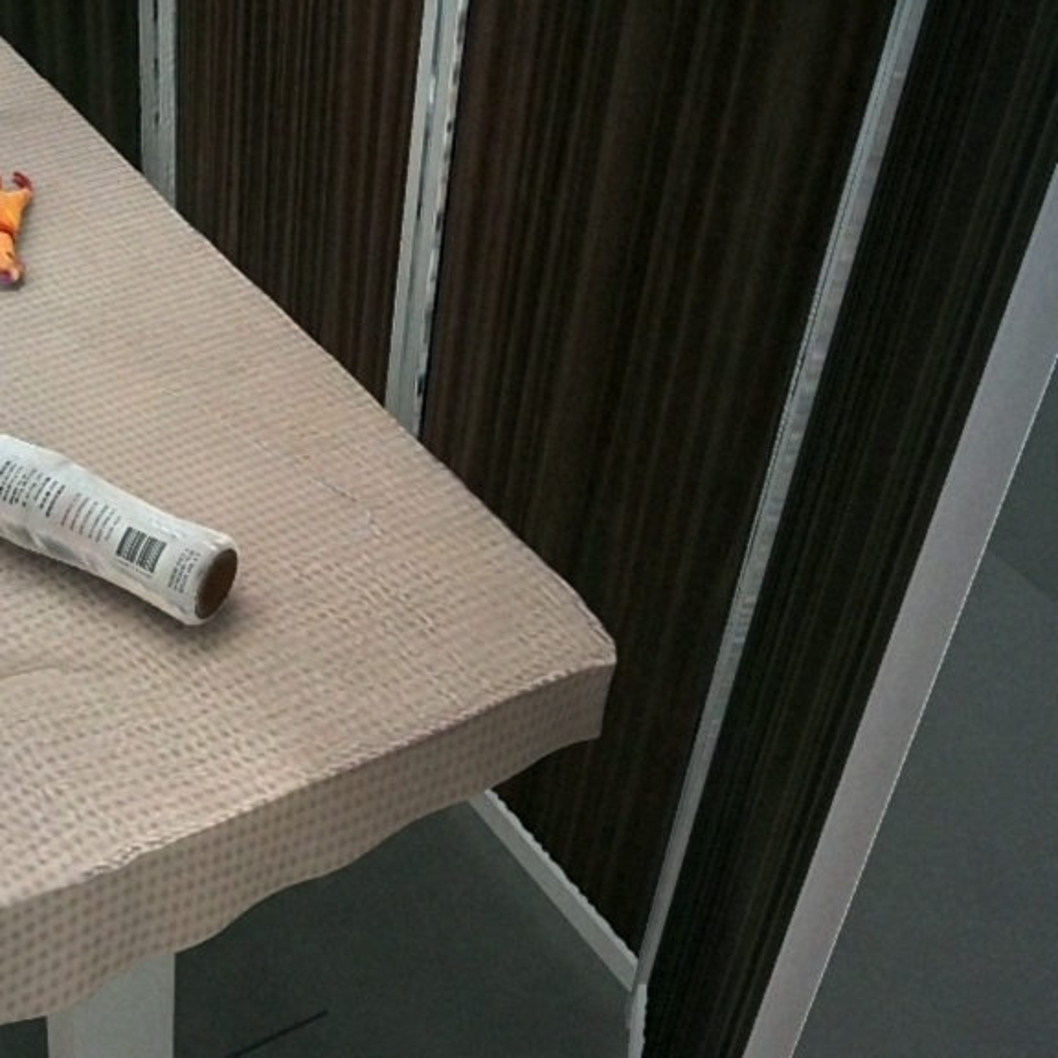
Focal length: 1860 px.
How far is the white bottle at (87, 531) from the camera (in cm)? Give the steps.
True size ≈ 5.6 cm
Endpoints: (71, 565), (110, 485)
Apparent size = √((110 − 71)² + (565 − 485)²) = 89 px
Distance = focal length × true size ÷ apparent size = 1860 × 5.6 ÷ 89 = 117.0 cm
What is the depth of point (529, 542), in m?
1.69
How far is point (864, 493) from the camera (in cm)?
102.1
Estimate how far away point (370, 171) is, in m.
1.76
